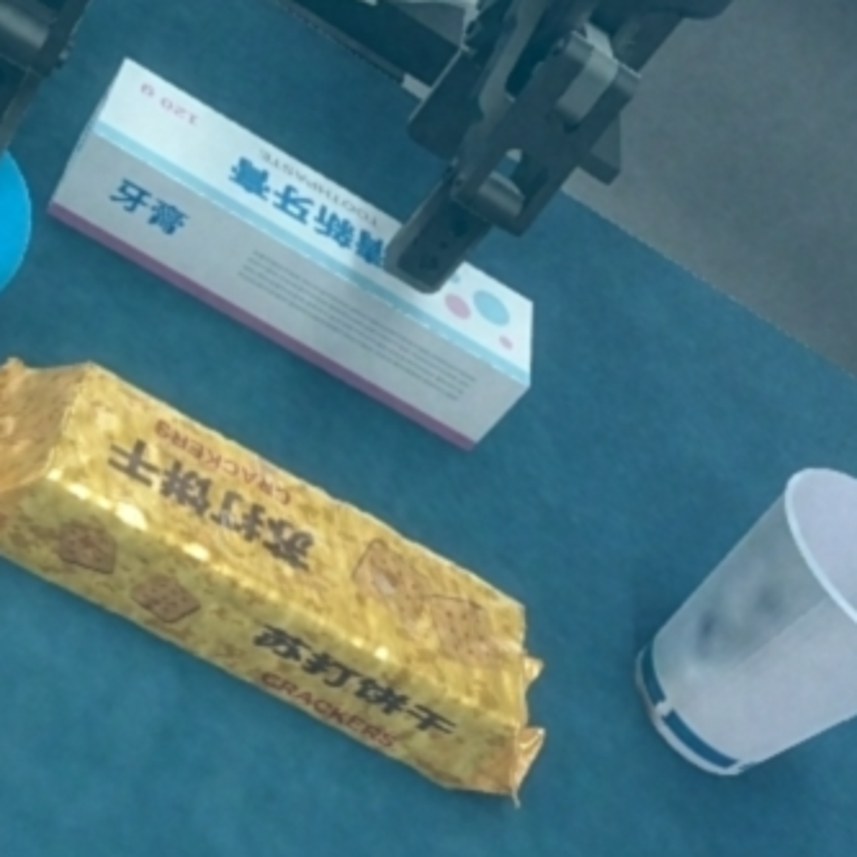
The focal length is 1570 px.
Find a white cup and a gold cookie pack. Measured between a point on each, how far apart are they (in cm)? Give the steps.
White cup: at (835, 575), depth ~ 56.6 cm
Gold cookie pack: at (96, 482), depth ~ 43.3 cm
Offset across the image ~ 25.4 cm
Depth offset = 56.6 - 43.3 = 13.3 cm
Straight-line distance = sqrt(offset across the image**2 + depth offset**2) = sqrt(25.4**2 + 13.3**2) = 28.7 cm
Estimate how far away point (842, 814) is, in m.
0.585
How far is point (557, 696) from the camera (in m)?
0.540
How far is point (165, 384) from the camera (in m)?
0.534
